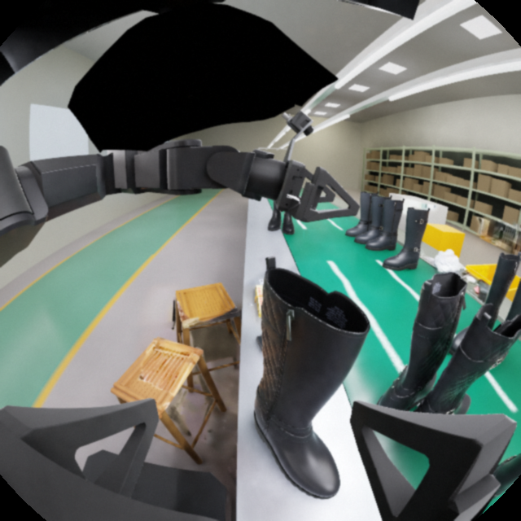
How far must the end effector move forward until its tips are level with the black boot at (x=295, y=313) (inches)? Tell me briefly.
The black boot at (x=295, y=313): 4.9in.
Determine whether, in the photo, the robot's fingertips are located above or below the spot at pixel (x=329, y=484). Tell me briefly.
The robot's fingertips appear above the spot at pixel (x=329, y=484) in the photo.
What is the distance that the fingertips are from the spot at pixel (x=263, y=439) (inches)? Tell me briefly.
13.6in away.
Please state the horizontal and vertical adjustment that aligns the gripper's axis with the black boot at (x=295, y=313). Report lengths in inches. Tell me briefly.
Just 1.4in to the right and 1.1in up.
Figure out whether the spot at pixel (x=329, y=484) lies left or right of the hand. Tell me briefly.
Right, I think.
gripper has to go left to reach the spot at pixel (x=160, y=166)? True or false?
true
